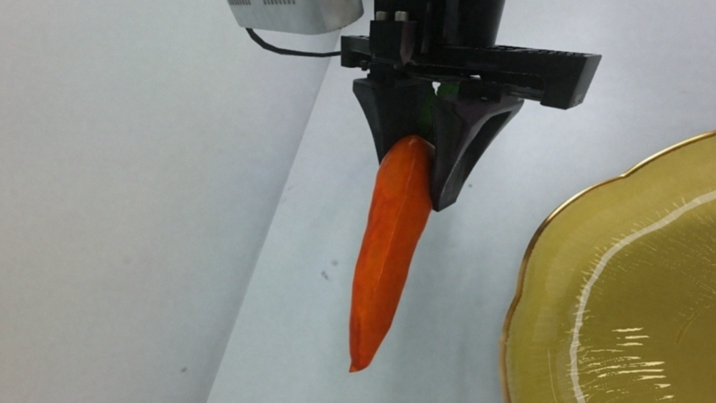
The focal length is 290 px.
Distance of pixel (445, 39) from the lens in inches?

~4.9 inches

Distance from pixel (375, 271) to pixel (577, 59) in inches?

~5.1 inches

Give the depth of pixel (366, 218) relative to the camera. Report lengths in inches.

~12.0 inches

If I'm looking through this camera, how far away is pixel (375, 271) in inches?

~6.5 inches

Please report the distance between the lens and pixel (577, 59). Report lengths in inches.

~4.2 inches

Tell me the distance from the camera to pixel (712, 89). Report lengths in inches.

~7.6 inches

